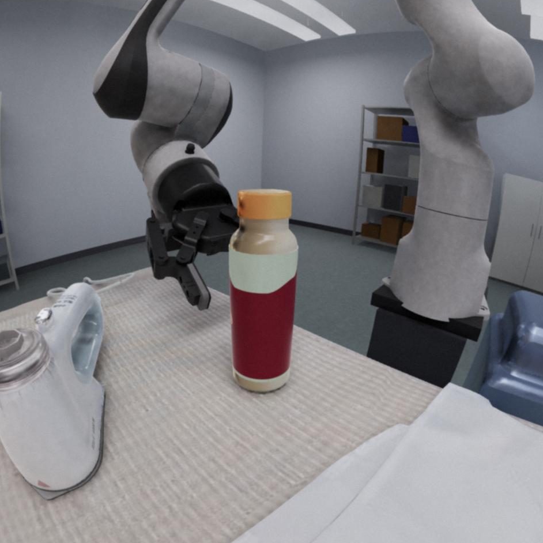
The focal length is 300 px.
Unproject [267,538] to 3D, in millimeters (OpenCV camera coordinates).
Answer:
(-2, 153, 126)

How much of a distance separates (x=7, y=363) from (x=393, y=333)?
17.28 inches

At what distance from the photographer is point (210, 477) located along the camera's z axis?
0.550ft

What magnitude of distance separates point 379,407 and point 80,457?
0.24m

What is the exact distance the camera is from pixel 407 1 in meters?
0.26

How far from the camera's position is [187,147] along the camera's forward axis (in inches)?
12.28

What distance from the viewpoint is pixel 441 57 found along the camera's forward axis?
0.26 m

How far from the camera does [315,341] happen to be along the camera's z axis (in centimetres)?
33.7

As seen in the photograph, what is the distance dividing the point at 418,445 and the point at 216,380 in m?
0.19

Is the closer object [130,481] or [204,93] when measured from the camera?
[130,481]

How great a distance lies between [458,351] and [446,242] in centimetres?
14.7

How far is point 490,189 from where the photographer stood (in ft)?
1.04

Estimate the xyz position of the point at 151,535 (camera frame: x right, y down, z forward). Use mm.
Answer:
(-70, 155, 119)

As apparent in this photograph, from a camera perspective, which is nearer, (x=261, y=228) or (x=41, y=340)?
(x=41, y=340)

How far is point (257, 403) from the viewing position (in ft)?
0.79

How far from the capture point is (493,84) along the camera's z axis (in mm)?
216

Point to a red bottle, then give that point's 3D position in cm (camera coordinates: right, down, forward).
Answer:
(270, 256), at (-0.1, -1.0, 21.0)

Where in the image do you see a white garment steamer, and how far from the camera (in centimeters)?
(50, 391), 13.3 centimeters
